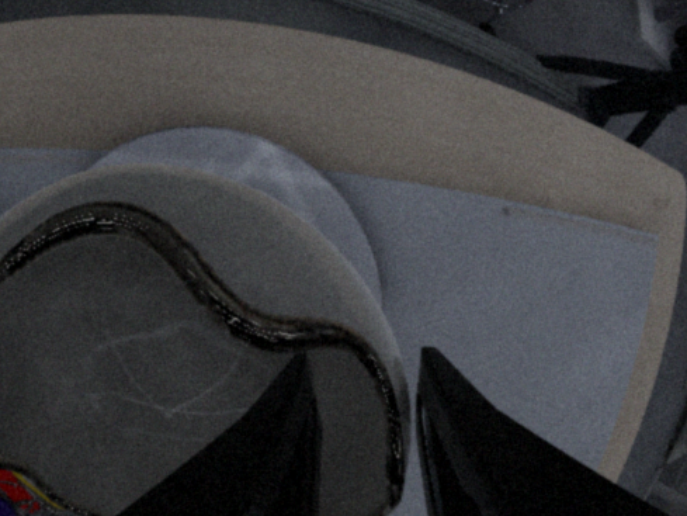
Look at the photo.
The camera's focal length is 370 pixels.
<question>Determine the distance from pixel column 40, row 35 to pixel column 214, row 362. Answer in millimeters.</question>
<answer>about 203 millimeters</answer>
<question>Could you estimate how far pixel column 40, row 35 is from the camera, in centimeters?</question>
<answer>about 13.4 centimeters</answer>
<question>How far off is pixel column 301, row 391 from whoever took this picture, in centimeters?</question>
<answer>about 7.8 centimeters</answer>
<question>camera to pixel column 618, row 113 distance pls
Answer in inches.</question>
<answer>about 35.5 inches</answer>
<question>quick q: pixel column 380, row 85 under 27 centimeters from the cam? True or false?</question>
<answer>true</answer>
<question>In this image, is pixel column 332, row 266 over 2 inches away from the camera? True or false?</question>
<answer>true</answer>
